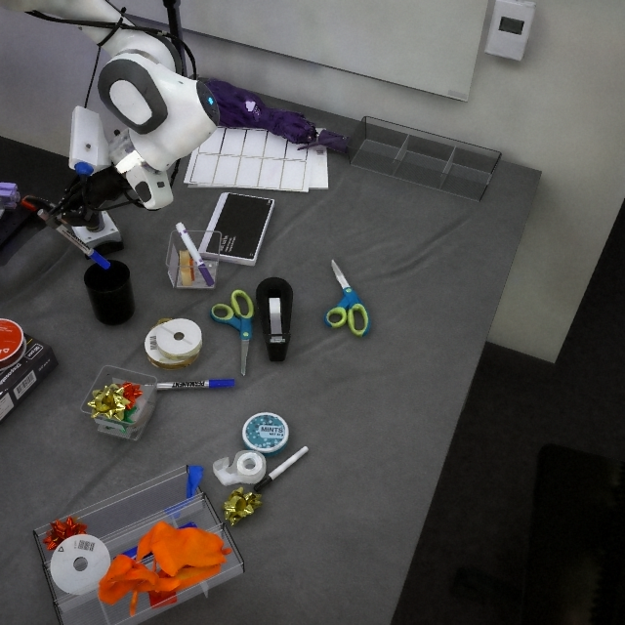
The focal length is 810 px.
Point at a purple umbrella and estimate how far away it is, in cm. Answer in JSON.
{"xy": [227, 96], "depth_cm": 190.9}
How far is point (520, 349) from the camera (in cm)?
232.5
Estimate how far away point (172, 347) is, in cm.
145.9
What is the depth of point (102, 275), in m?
1.529
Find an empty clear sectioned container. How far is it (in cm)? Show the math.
Position in the image: (476, 163)
Edges: (350, 137), (491, 177)
Size in the image = √((491 − 350)² + (177 − 137)²) = 147 px
Real size ≈ 33.8 cm
Distance from the camera = focal length × real size / size in the image = 810 × 33.8 / 147 = 186.2 cm
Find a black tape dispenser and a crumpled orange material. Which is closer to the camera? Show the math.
Black tape dispenser: at (275, 324), depth ≈ 147.6 cm
Crumpled orange material: at (199, 547), depth ≈ 111.9 cm
Compare the depths: 111.9 < 147.6
Closer: crumpled orange material
